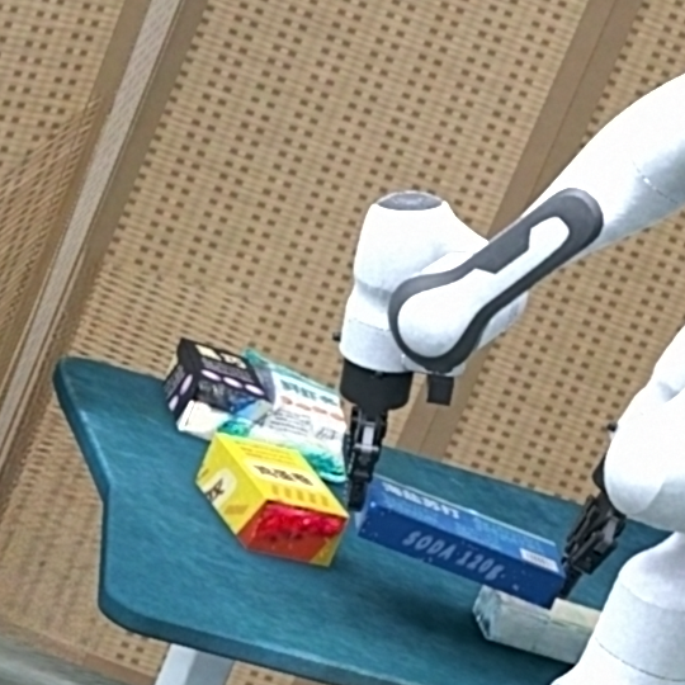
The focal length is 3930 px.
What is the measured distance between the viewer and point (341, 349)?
160.08 inches

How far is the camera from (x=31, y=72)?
15.121ft

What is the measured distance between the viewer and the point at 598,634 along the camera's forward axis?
3883 mm

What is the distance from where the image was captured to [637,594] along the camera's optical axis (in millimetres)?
3843

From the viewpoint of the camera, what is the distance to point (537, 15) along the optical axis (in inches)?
206.44

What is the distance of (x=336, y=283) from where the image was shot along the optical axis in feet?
17.529

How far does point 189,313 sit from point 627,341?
601 millimetres

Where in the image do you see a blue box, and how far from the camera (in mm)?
(428, 535), 4106 mm

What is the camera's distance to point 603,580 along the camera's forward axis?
179.10 inches

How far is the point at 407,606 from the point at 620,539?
1.868 feet

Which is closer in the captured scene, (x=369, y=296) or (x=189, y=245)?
(x=369, y=296)

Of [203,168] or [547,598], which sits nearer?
[547,598]

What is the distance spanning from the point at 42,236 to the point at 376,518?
81.2cm

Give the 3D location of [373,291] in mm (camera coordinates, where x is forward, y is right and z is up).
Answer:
(4016, 32, 52)

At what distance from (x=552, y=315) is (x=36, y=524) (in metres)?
0.768

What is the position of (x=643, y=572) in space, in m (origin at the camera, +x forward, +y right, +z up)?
(3.852, 0.296, -0.226)

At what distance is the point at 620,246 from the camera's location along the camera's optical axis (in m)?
5.346

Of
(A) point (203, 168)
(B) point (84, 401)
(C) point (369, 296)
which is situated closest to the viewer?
(C) point (369, 296)
